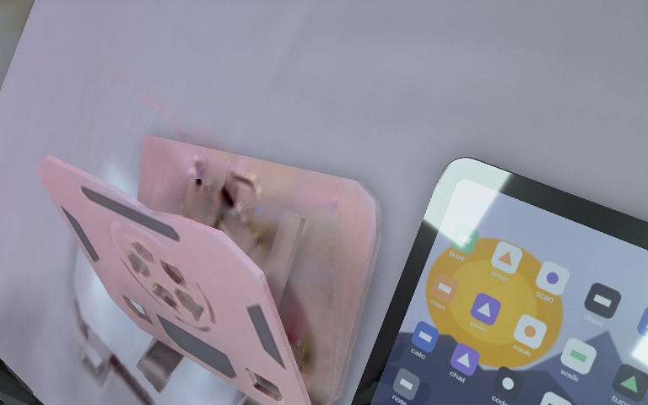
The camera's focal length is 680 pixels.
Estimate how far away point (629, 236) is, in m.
0.24
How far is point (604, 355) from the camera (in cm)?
24.6
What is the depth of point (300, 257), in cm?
33.1
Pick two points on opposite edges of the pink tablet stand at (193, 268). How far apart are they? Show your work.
Real size ≈ 12.6 cm
Opposite edges: (169, 380), (219, 150)
Size in pixels = √((219 - 169)² + (380 - 150)²) = 235 px
